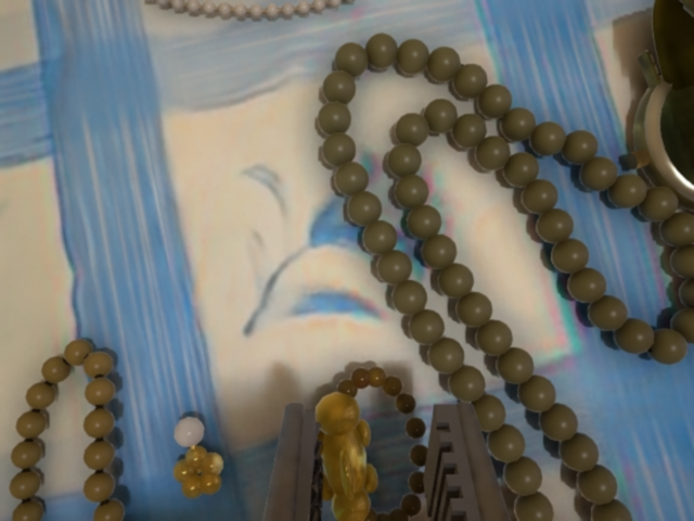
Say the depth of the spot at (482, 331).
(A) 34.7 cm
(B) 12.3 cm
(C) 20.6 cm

(B) 12.3 cm

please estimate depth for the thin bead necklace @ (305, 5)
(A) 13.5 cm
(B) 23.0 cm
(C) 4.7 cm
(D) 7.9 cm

(A) 13.5 cm

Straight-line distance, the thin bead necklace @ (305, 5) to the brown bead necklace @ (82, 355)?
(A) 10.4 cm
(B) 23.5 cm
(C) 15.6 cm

(A) 10.4 cm

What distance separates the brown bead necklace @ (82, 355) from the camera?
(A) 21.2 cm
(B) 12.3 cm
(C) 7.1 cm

(B) 12.3 cm

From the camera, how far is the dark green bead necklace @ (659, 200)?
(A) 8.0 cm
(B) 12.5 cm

(B) 12.5 cm

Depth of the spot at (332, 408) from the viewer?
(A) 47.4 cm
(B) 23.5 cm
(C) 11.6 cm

(C) 11.6 cm

